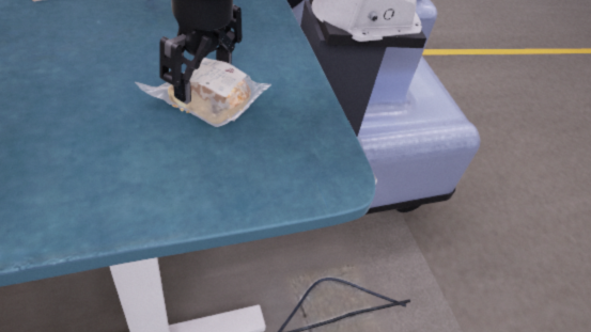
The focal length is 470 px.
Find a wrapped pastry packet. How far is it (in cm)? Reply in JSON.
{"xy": [220, 80], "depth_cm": 66.2}
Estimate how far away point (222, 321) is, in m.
1.246
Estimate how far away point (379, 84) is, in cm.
129.3
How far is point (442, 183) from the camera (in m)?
1.476
